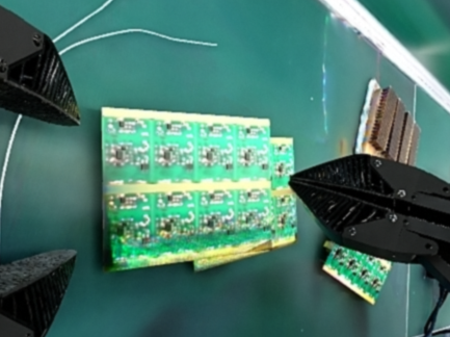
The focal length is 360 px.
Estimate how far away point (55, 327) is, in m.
0.208
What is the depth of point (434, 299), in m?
0.610
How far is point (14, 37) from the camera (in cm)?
12.6
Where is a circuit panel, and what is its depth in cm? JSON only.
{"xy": [187, 208], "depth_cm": 24.1}
